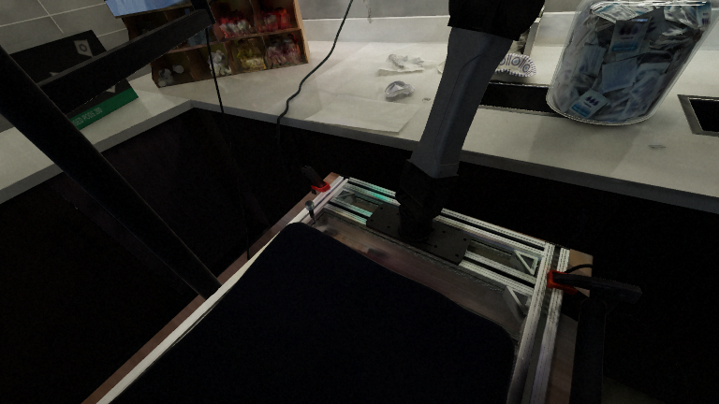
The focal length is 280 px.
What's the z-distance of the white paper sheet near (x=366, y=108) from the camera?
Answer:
0.817 m.
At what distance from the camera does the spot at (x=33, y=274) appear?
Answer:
0.861 m.
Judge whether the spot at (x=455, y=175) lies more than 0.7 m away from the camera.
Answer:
No.
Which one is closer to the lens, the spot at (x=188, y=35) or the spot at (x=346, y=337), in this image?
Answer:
The spot at (x=346, y=337).
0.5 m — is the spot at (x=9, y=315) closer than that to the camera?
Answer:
No.
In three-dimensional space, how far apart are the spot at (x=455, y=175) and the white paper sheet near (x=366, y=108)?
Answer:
0.457 m.
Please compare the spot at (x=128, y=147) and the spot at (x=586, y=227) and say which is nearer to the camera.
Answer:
The spot at (x=586, y=227).
